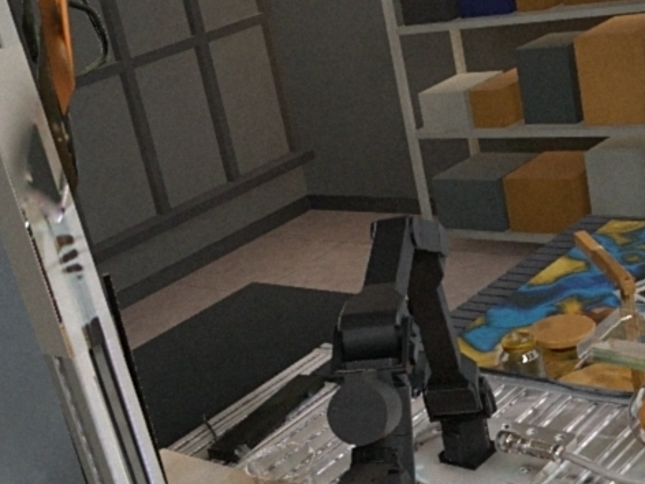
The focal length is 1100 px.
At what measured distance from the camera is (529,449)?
4.753ft

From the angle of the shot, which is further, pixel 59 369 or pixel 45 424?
pixel 45 424

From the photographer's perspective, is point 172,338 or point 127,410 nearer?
point 127,410

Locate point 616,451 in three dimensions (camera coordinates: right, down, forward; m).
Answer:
(0.400, 0.285, 1.510)

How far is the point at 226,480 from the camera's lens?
64.93 inches

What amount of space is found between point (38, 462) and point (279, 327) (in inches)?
31.65

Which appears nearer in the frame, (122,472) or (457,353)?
(122,472)

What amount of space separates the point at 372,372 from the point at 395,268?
16.1cm

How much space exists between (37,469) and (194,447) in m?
0.261

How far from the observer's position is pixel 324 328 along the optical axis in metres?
2.294

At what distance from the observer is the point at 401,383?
1082mm

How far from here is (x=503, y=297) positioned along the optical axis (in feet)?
7.813

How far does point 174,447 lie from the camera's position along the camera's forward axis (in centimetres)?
178.8

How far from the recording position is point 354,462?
1.068m

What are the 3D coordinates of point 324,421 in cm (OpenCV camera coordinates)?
(0.3, 28.9, 176.8)

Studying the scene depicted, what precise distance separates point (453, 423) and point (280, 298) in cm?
105.9

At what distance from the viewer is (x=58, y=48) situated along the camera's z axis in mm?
568
